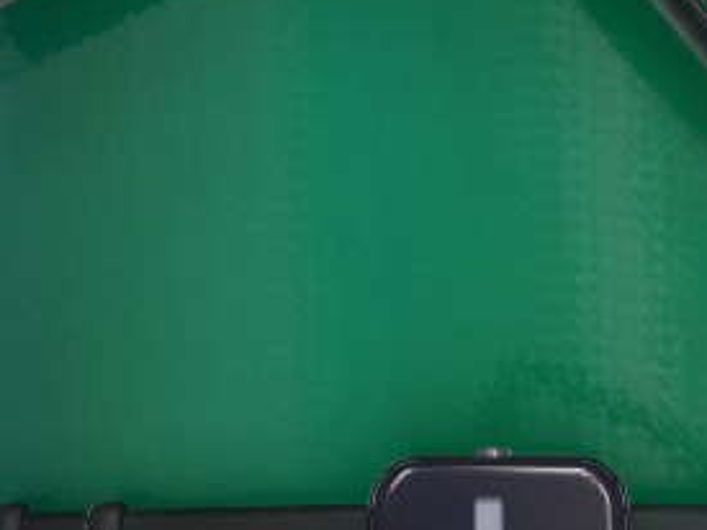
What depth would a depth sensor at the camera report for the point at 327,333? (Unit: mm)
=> 216 mm.
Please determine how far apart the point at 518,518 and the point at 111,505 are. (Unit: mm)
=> 67 mm.
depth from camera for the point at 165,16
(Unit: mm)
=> 224 mm.
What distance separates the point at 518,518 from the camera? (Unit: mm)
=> 192 mm.
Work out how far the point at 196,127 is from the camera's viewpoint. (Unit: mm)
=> 222 mm.
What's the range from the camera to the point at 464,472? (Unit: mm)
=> 195 mm.
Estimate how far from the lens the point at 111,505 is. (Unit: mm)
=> 211 mm.
